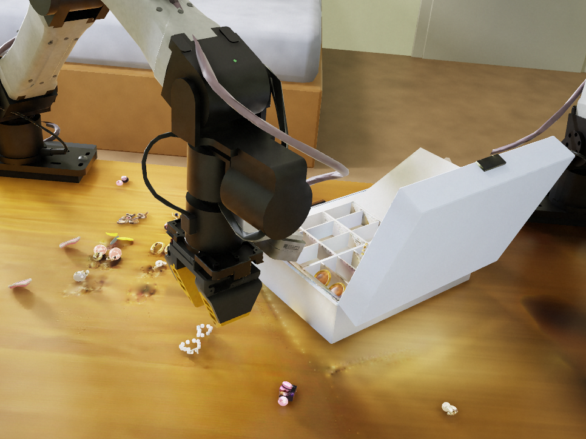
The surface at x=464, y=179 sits 645 millimeters from the camera.
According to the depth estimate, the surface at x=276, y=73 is 2550 millimeters from the camera.
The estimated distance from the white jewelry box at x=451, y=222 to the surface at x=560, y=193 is 428 millimeters.
